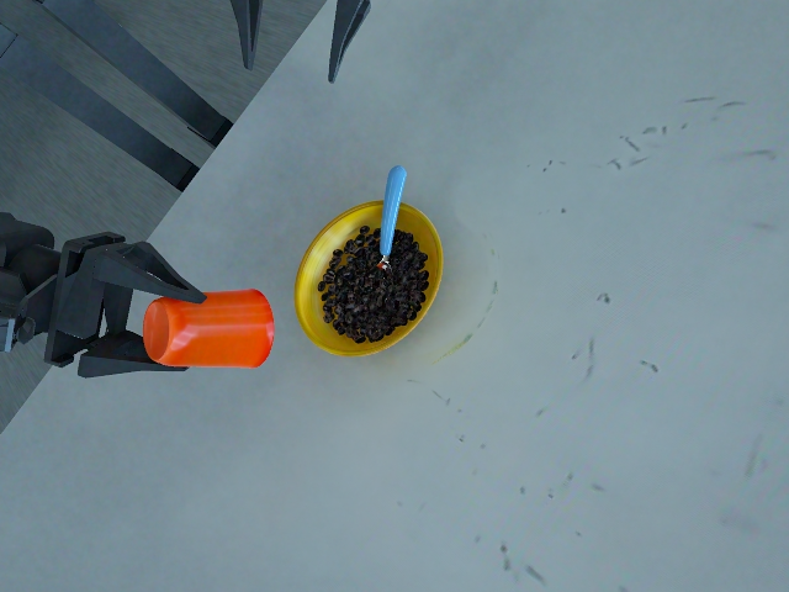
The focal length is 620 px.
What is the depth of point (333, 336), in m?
0.567
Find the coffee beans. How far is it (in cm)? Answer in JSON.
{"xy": [369, 301], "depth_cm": 56.8}
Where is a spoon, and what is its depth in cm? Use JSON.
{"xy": [388, 210], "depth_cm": 55.9}
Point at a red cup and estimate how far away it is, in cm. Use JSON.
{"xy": [186, 326], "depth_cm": 46.8}
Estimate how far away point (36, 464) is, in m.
0.739
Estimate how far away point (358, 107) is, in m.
0.710
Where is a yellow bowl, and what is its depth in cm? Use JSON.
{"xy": [312, 306], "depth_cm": 58.5}
